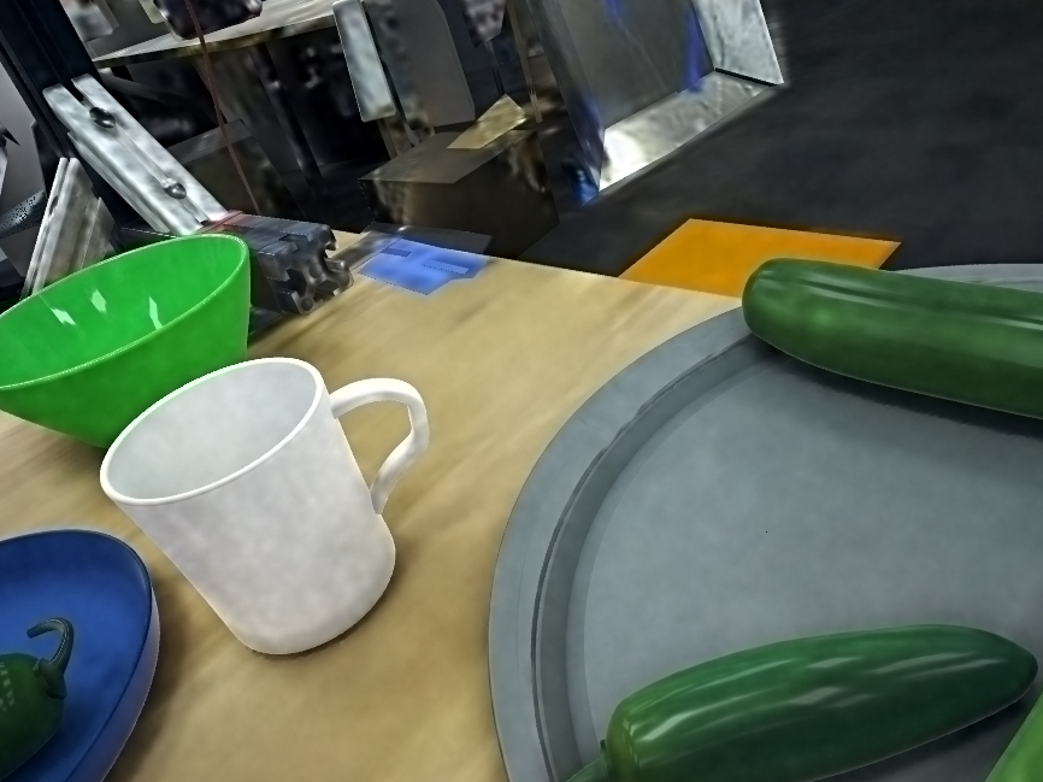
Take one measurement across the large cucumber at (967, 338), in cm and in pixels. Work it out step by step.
Actual size ≈ 4.2 cm
Edge pixels: (956, 400), (978, 283)
Size in pixels = √((978 - 956)² + (400 - 283)²) = 119 px
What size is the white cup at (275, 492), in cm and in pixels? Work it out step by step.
Actual size ≈ 9.1 cm
Edge pixels: (185, 575), (400, 380)
Size in pixels = √((400 - 185)² + (575 - 380)²) = 290 px
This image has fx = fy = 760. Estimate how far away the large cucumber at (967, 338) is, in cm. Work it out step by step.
Depth = focal length · actual size / size in pixels = 760 · 4.2 / 119 = 26.8 cm
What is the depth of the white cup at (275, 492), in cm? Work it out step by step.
Depth = focal length · actual size / size in pixels = 760 · 9.1 / 290 = 23.8 cm
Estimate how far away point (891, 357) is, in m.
0.276
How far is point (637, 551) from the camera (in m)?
0.266
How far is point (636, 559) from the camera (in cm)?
26.3
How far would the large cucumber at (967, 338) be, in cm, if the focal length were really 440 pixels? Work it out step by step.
Depth = focal length · actual size / size in pixels = 440 · 4.2 / 119 = 15.5 cm
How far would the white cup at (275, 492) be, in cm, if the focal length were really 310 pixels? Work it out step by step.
Depth = focal length · actual size / size in pixels = 310 · 9.1 / 290 = 9.7 cm
